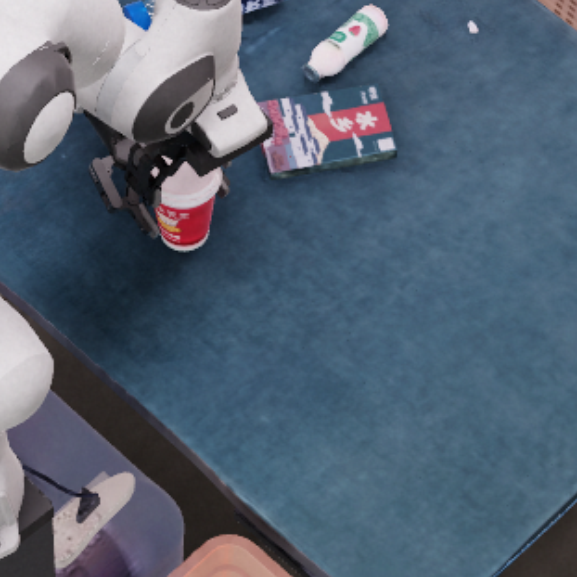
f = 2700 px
> Determine whether the flat box at x=294, y=143 is positioned at a distance of less than 1 metre from the camera. Yes or no?
no
> In this picture, how far from the camera is the spot at pixel x=516, y=546 (meters)?
2.79
> For this image, determine the depth of the red paper cup at x=190, y=229. I need it in meters.
2.92
> Depth to the spot at pixel x=420, y=206, please. I need it in meters.
3.01
> How far is the red paper cup at x=190, y=229 away from the flat box at x=294, y=143 (meters)?
0.19
